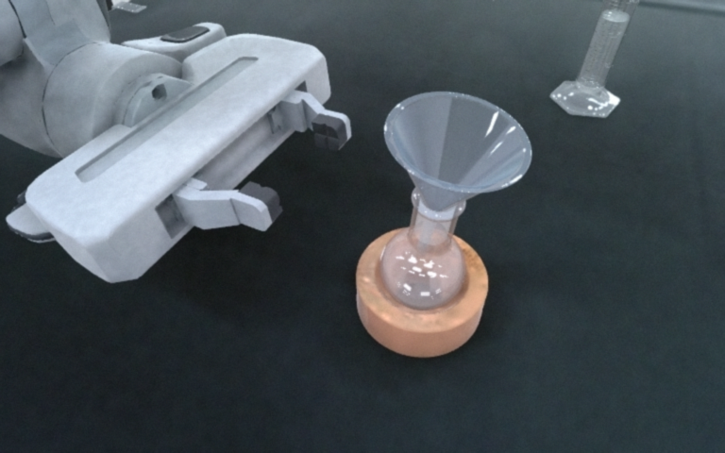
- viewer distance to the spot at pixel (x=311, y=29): 578 millimeters.
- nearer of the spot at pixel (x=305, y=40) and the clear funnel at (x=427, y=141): The clear funnel at (x=427, y=141).
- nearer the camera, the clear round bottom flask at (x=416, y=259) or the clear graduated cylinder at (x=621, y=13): The clear round bottom flask.
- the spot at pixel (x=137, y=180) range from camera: 232 millimeters.
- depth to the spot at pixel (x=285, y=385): 266 millimeters.
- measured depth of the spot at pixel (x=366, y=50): 538 millimeters.
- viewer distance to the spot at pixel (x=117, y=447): 245 millimeters.
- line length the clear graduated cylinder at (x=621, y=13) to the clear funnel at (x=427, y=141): 272 millimeters.
